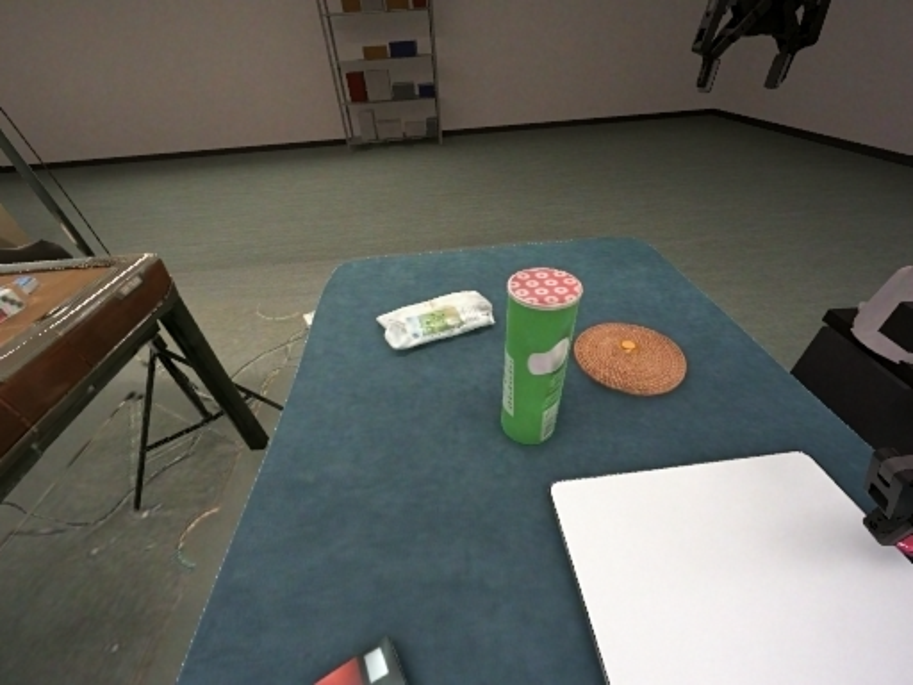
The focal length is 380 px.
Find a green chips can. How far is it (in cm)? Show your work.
Location: (528, 384)
Edge pixels: (504, 368), (564, 375)
Apparent span = √((564 - 504)² + (375 - 368)²) = 60 px
Real span ≈ 6.3 cm
Depth = focal length × real span / apparent span = 380 × 6.3 / 60 = 39.9 cm
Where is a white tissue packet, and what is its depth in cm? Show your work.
Location: (405, 320)
Edge pixels: (385, 334), (490, 304)
Apparent span = √((490 - 385)² + (334 - 304)²) = 109 px
Real span ≈ 18.6 cm
Depth = focal length × real span / apparent span = 380 × 18.6 / 109 = 64.8 cm
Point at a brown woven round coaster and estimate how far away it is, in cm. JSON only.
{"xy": [667, 370], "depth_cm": 53.4}
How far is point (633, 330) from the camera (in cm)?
60.5
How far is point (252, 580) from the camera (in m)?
0.360
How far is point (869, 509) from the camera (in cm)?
37.9
